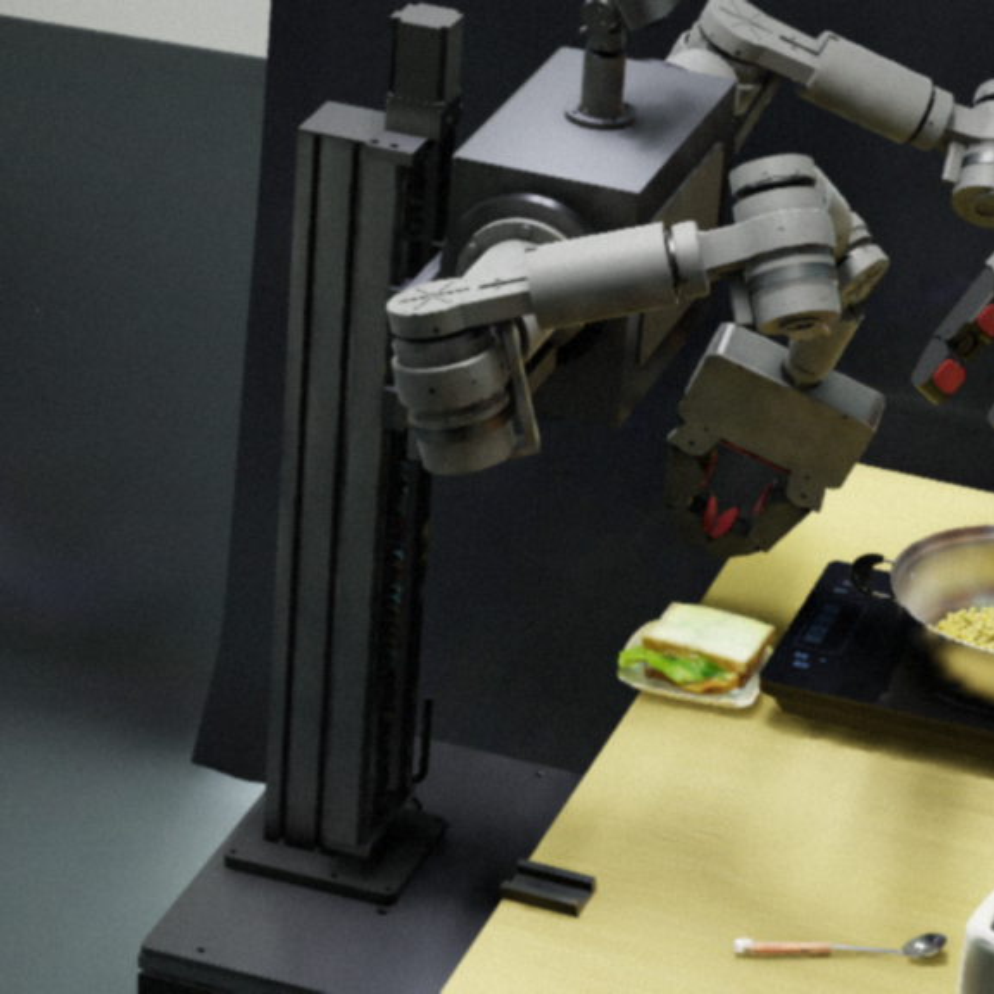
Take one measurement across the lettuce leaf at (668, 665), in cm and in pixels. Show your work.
True size ~ 11.5 cm
Edge pixels: (619, 657), (735, 676)
Size in pixels = sqrt((735 - 619)**2 + (676 - 657)**2) = 118 px
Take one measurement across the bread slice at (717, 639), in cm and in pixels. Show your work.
True size ~ 11.1 cm
Edge pixels: (655, 623), (764, 651)
Size in pixels = sqrt((764 - 655)**2 + (651 - 623)**2) = 113 px
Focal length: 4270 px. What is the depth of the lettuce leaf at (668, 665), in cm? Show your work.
Depth = focal length * true size / size in pixels = 4270 * 11.5 / 118 = 416.1 cm
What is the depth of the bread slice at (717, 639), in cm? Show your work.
Depth = focal length * true size / size in pixels = 4270 * 11.1 / 113 = 419.4 cm
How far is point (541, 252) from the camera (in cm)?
367.9
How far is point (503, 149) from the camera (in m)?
3.945
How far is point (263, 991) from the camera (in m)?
4.259
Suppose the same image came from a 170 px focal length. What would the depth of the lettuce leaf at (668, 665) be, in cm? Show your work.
Depth = focal length * true size / size in pixels = 170 * 11.5 / 118 = 16.6 cm
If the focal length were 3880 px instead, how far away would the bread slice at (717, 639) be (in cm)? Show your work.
Depth = focal length * true size / size in pixels = 3880 * 11.1 / 113 = 381.1 cm
